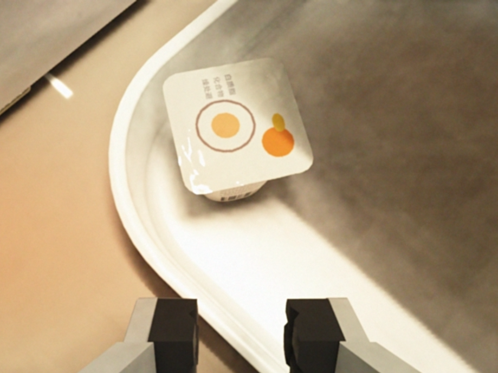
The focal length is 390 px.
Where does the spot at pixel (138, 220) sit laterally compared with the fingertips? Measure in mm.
Left 44 millimetres.
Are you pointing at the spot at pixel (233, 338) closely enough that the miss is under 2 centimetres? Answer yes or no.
No.
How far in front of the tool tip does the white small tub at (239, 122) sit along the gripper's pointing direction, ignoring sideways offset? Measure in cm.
Roughly 10.9 centimetres.
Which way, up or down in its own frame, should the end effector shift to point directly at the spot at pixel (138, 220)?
Down.
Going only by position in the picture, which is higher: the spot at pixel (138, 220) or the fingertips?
The spot at pixel (138, 220).
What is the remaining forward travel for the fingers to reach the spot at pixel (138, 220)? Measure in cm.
Roughly 8.5 centimetres.
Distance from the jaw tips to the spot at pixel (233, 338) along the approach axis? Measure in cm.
Roughly 5.3 centimetres.
